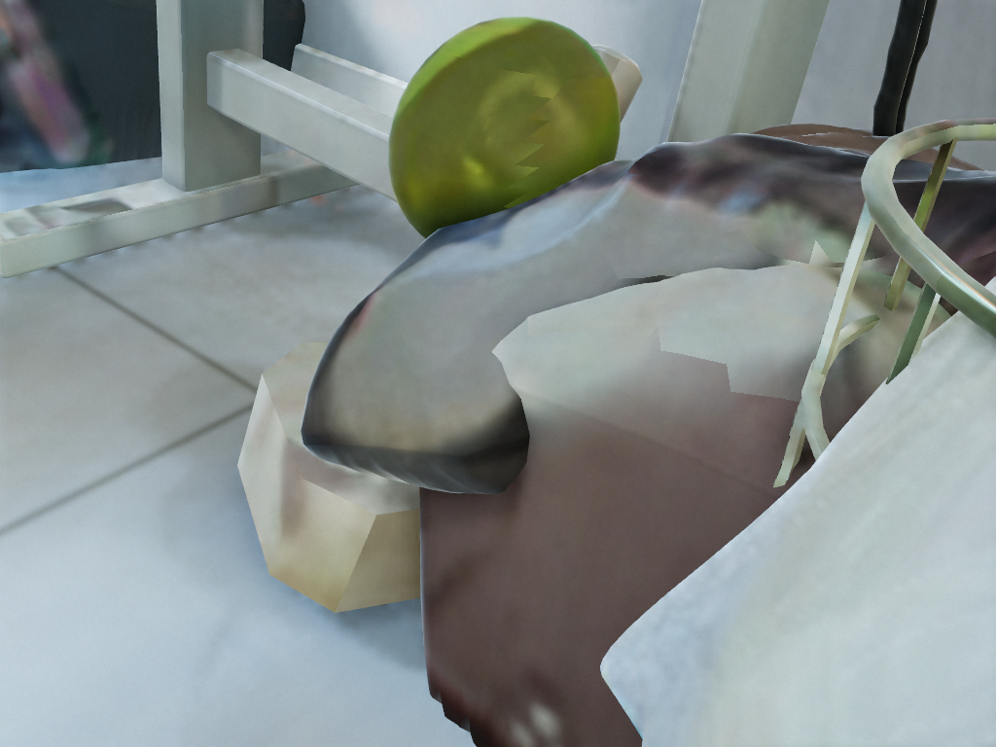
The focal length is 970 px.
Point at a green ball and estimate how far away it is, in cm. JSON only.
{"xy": [561, 119], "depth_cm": 31.0}
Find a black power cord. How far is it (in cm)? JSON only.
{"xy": [884, 118], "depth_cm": 37.5}
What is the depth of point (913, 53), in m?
0.362
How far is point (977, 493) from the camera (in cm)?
12.2
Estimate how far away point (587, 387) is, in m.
0.275
